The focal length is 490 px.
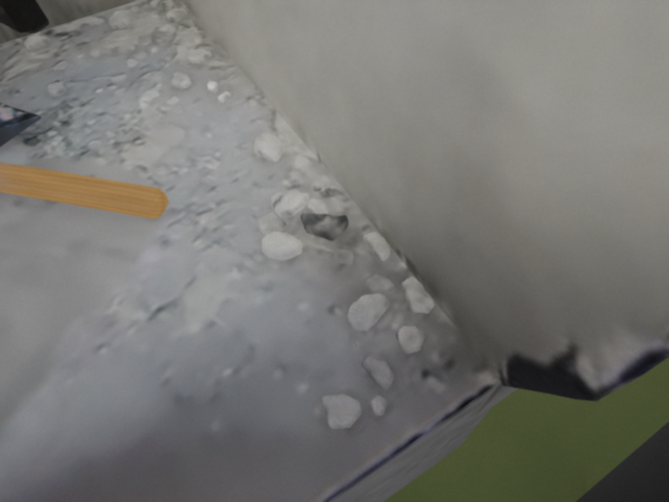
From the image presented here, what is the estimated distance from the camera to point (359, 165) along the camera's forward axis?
0.443 meters

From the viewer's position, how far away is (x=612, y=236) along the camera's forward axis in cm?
23.4

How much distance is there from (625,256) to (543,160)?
0.199ft

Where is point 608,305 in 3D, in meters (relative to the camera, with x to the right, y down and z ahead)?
(0.143, 0.028, 0.257)

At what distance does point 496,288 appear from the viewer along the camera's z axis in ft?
1.117

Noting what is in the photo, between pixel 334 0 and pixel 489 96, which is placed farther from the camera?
pixel 334 0

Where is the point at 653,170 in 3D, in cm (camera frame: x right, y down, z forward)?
(13.0, -3.3, 20.0)

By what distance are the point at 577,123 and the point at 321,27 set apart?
0.234 m

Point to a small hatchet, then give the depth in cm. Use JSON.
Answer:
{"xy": [88, 189], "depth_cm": 47.0}

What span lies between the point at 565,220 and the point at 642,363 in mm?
85

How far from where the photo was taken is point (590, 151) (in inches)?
8.76

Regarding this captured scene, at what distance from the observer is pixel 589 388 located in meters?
0.303

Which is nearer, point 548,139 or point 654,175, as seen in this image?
point 654,175

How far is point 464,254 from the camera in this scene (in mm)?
357

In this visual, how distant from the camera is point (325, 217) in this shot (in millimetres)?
466

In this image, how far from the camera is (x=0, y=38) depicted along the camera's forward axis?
0.646 m

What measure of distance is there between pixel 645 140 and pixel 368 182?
263 mm

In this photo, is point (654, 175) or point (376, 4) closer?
point (654, 175)
